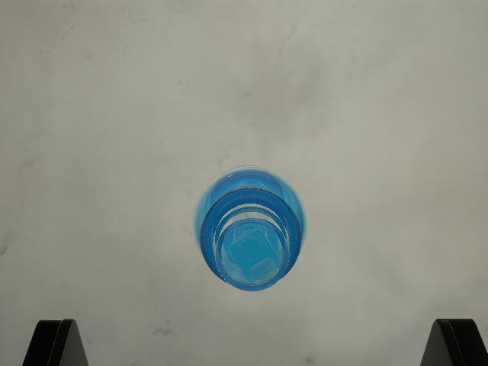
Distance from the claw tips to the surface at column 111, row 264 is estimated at 12 centimetres.
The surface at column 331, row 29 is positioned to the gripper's right.
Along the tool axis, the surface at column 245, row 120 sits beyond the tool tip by 12 centimetres.
